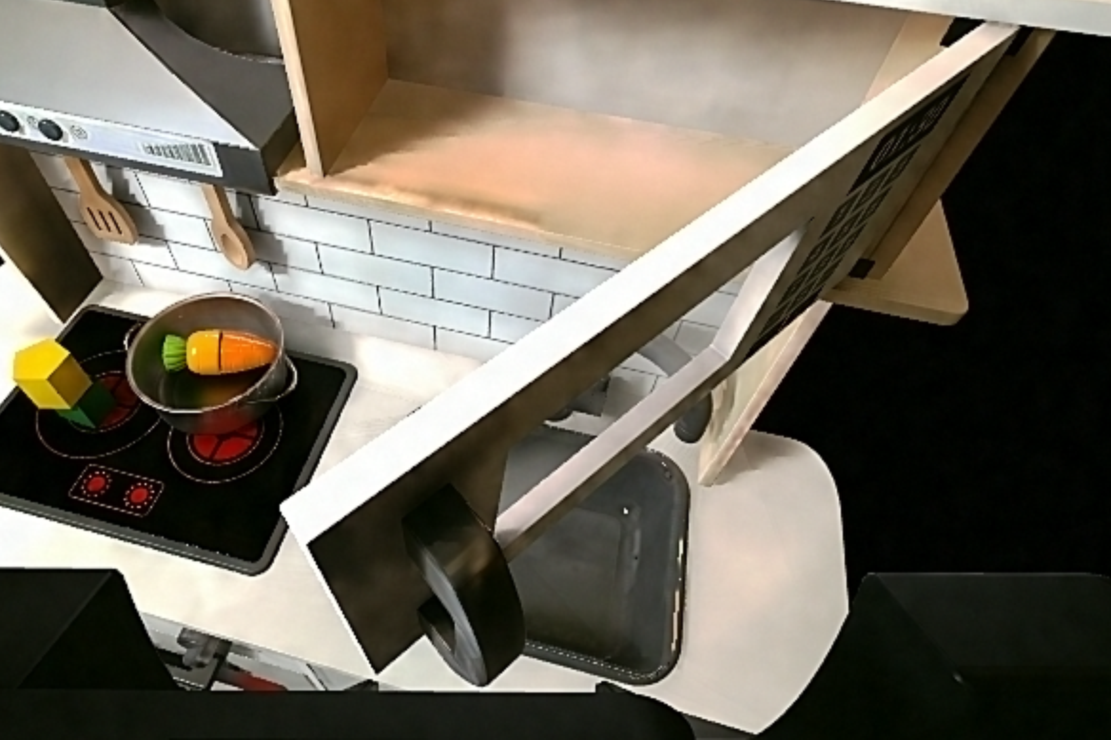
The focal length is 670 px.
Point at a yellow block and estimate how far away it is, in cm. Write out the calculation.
Location: (65, 383)
Opposite edges: (24, 348), (75, 403)
Span in pixels = sqrt((75 - 24)**2 + (403 - 348)**2) = 75 px
True span ~ 5.4 cm
Distance from the camera = focal length * true span / span in pixels = 670 * 5.4 / 75 = 48.2 cm
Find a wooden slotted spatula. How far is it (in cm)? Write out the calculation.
Location: (105, 225)
Opposite edges: (64, 163), (125, 243)
Span in pixels = sqrt((125 - 64)**2 + (243 - 163)**2) = 101 px
True span ~ 7.9 cm
Distance from the camera = focal length * true span / span in pixels = 670 * 7.9 / 101 = 52.4 cm
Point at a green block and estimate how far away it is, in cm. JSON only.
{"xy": [90, 406], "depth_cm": 53.8}
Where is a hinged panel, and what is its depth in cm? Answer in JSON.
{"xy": [389, 539], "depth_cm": 13.8}
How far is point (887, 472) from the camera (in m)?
1.161
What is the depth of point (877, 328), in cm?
136.6
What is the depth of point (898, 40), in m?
0.325
